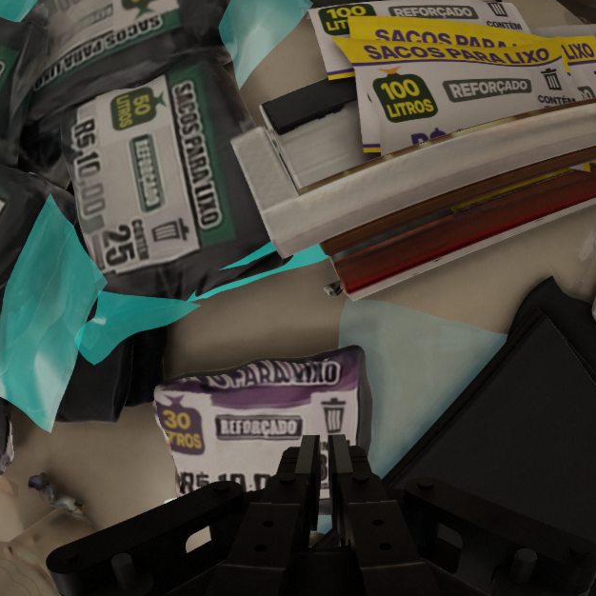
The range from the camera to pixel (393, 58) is 198 mm.
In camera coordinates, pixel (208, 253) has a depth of 241 mm.
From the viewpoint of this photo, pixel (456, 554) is 86 mm away.
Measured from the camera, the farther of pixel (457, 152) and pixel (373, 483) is pixel (457, 152).
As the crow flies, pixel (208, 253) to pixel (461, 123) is 171 mm.
